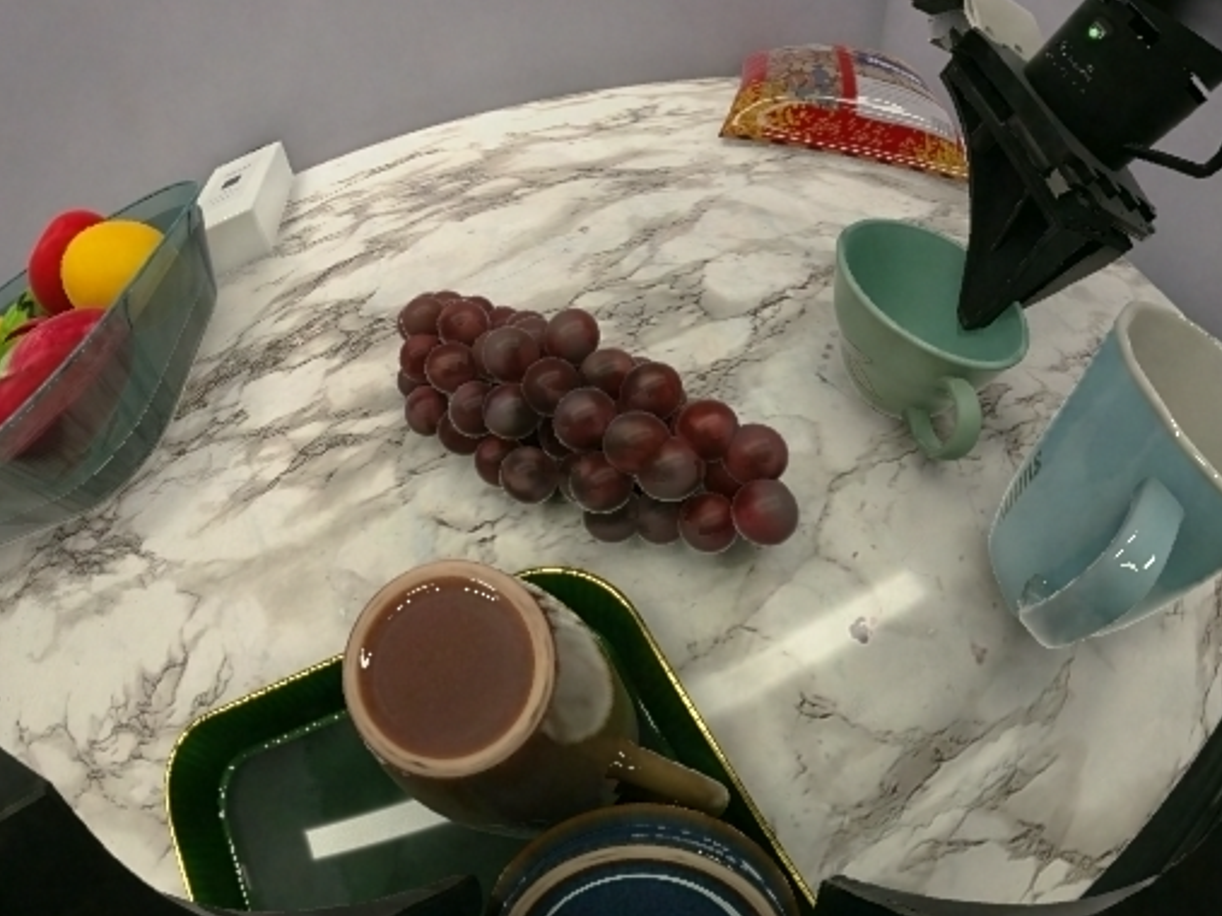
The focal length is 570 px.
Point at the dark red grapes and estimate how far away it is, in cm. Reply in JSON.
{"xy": [688, 442], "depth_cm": 17.7}
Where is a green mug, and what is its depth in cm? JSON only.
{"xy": [888, 268], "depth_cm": 23.8}
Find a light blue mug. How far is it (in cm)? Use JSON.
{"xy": [1129, 480], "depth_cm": 11.0}
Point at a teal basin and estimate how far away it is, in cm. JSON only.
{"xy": [109, 410], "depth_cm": 18.4}
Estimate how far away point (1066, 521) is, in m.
0.137
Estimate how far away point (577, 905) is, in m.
0.077
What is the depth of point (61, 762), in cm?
14.1
